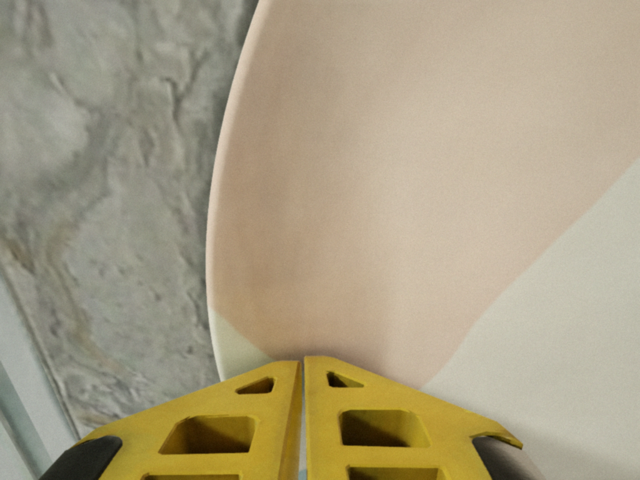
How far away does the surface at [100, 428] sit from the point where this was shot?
I'd estimate 0.066 m.
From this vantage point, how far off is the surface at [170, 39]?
The surface at [170, 39] sits about 0.068 m away.
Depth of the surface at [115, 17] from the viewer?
It's roughly 0.067 m from the lens.
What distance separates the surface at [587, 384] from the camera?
I'd say 0.088 m.
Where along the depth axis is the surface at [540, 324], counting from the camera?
0.083 m or so.
